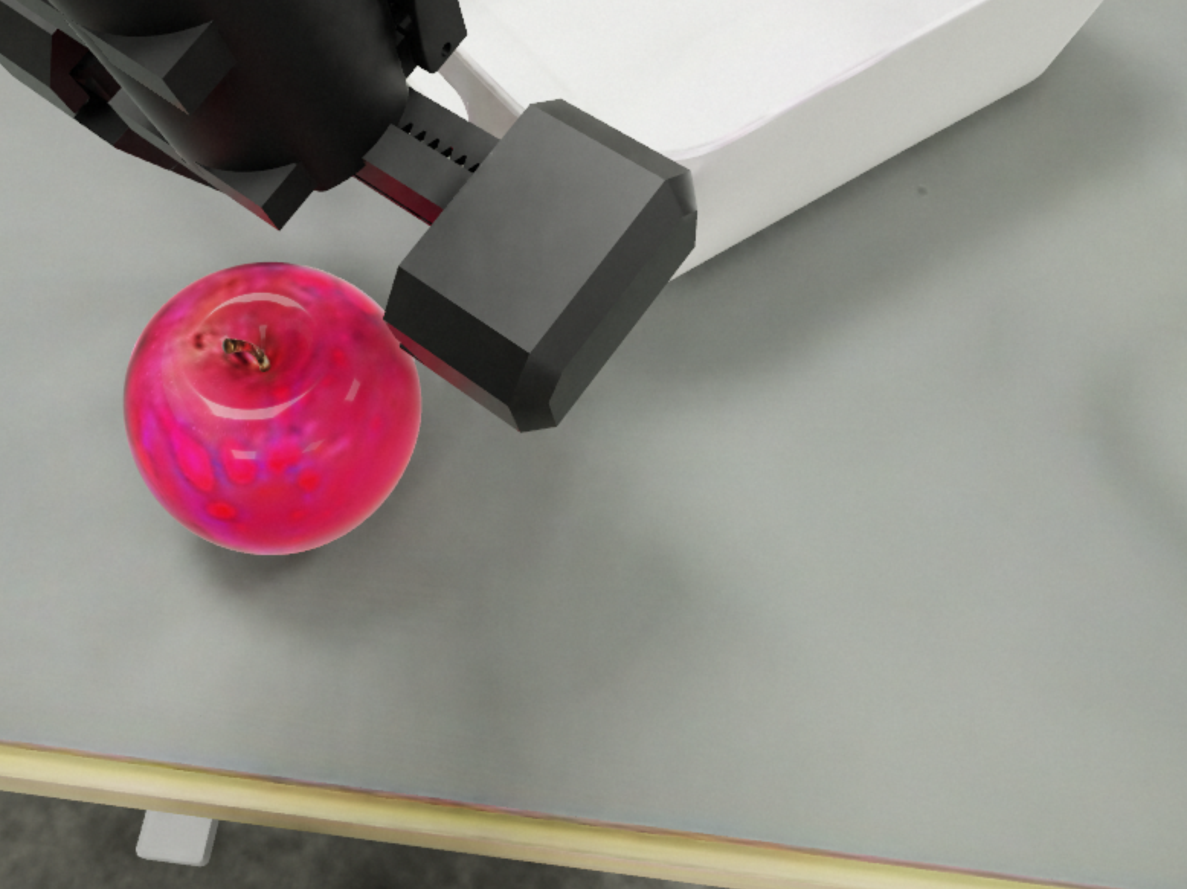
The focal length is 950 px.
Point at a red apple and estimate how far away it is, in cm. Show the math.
Location: (310, 432)
Opposite edges: (194, 282), (347, 532)
Size in the image = √((347 - 194)² + (532 - 282)²) = 293 px
Physical size ≈ 7.9 cm
Distance = focal length × physical size / size in the image = 950 × 7.9 / 293 = 25.6 cm
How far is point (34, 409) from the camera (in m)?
0.316
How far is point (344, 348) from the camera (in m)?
0.246
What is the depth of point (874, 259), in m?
0.355
